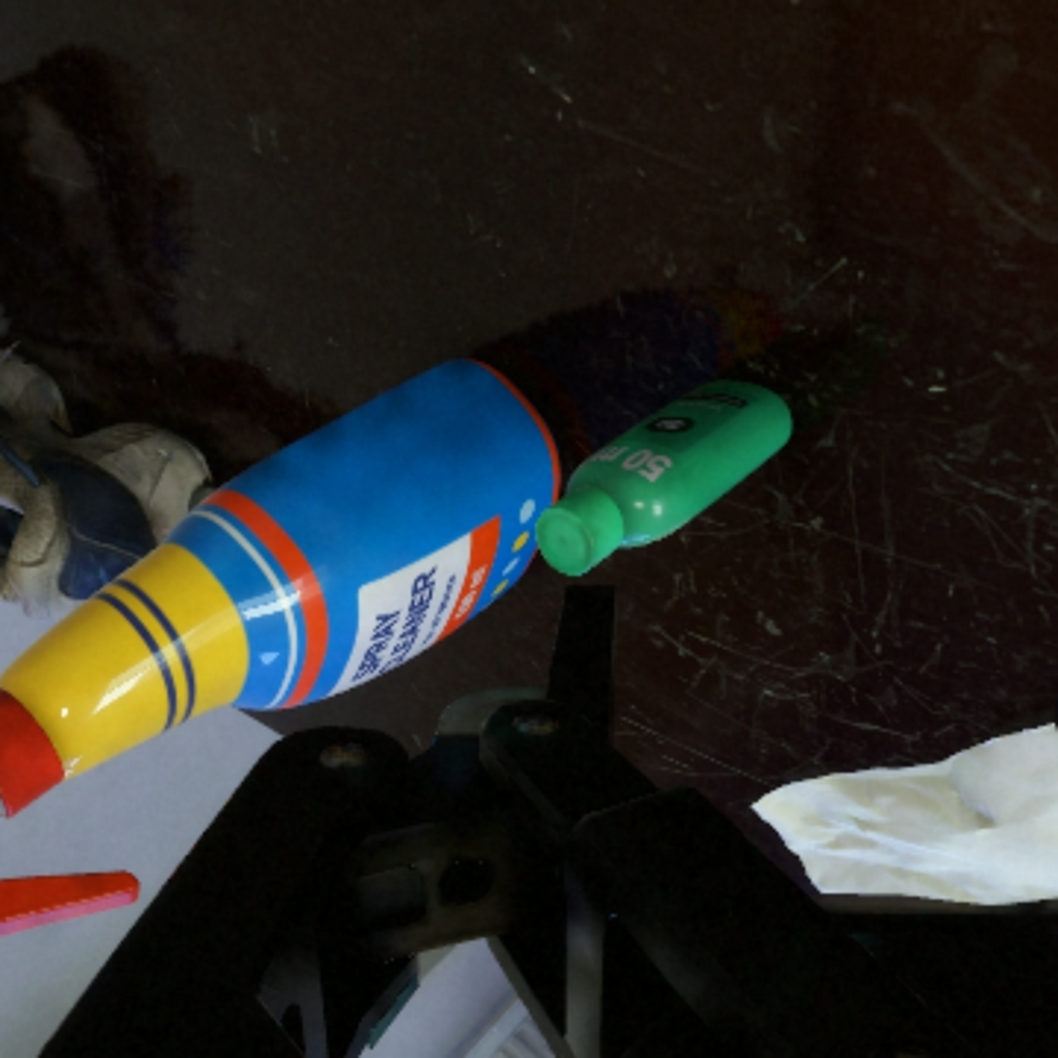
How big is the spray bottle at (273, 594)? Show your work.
Real size: about 19.3 cm
Edge pixels: (41, 727), (552, 435)
Apparent size = sqrt((552 - 41)^2 + (727 - 435)^2) = 589 px
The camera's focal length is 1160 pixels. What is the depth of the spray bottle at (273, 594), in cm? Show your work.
Distance = focal length * real size / apparent size = 1160 * 19.3 / 589 = 38.0 cm
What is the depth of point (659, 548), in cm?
44.6
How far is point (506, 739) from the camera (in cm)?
11.5
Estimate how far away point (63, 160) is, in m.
0.56
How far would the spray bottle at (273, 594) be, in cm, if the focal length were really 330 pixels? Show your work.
Distance = focal length * real size / apparent size = 330 * 19.3 / 589 = 10.8 cm
